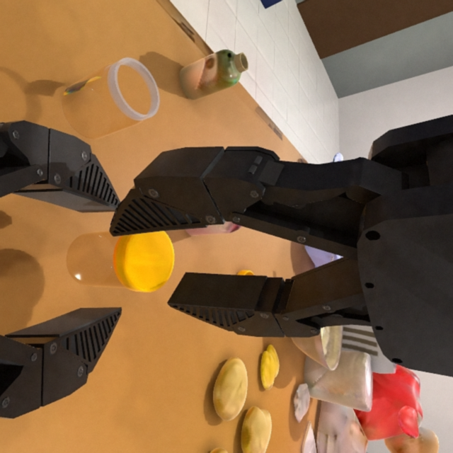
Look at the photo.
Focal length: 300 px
Prompt: Teleop check — nudging the hand 26 cm forward, would it still be short of the small bottle at <210, 74>?
Response: Nope.

Prompt: Does the spot at <256, 251> sit on the left-hand side of the gripper in this picture?
Response: Nope.

Prompt: remaining end effector advance to the spot at <156, 448>? Tell me briefly.
Response: 9.2 cm or so.

Prompt: Looking down the gripper's axis, how far ahead of the tips is the spot at <256, 251>? Tell me briefly.
Response: 27.3 cm or so.

Prompt: Which way should the end effector shift to line up with the small bottle at <210, 74>, left or right? Tell me briefly.
Response: For the small bottle at <210, 74>, it's right.

Prompt: what in-plane offset gets the end effector aligned with the spot at <174, 322> in the wrist cam view
Tell me briefly.
Response: Shift it 2.3 cm right and 6.6 cm down.

